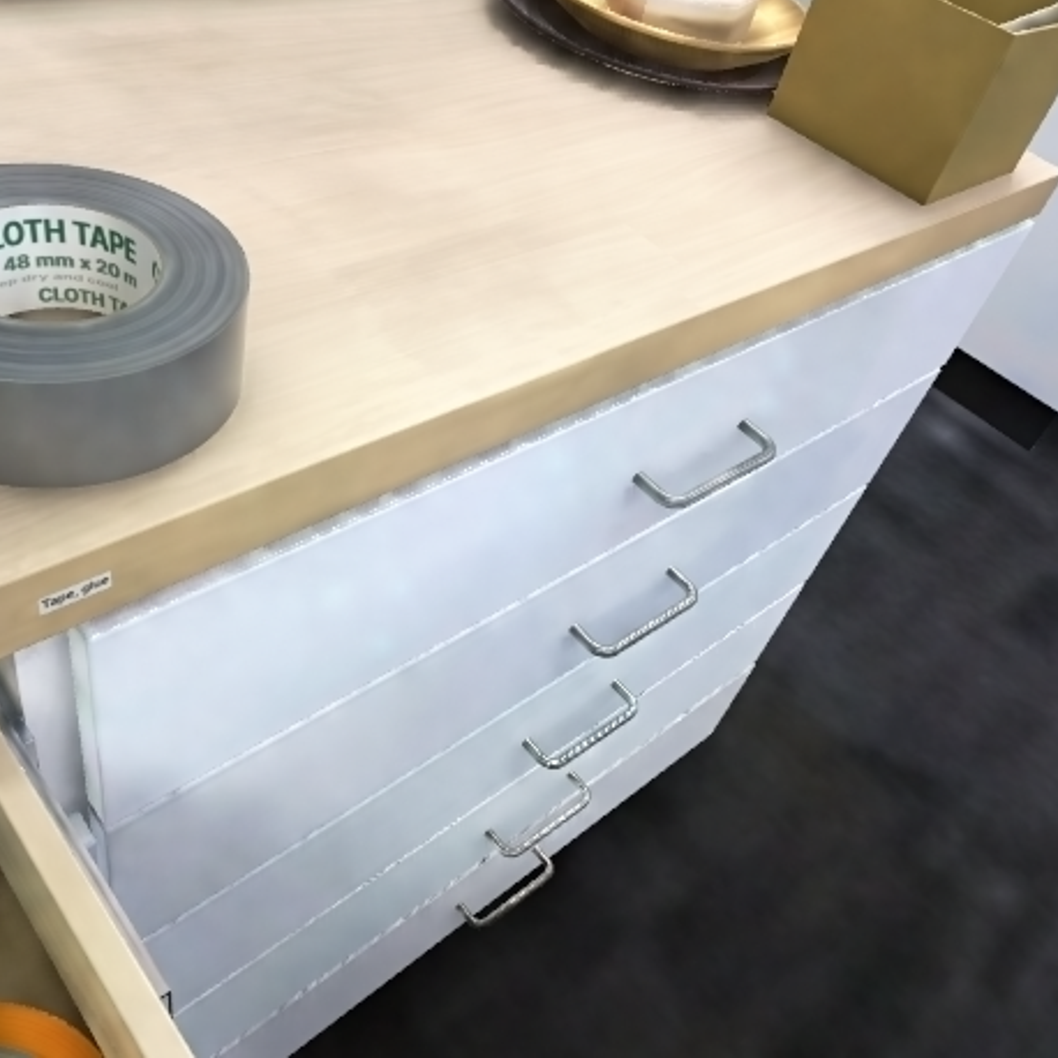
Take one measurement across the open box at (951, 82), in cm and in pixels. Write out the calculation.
Actual size ≈ 17.9 cm
Edges: (806, 17), (1041, 123)
Apparent size = √((1041 - 806)² + (123 - 17)²) = 258 px
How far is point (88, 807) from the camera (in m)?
0.49
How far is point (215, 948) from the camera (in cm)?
66.3
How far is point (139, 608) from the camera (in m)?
0.39
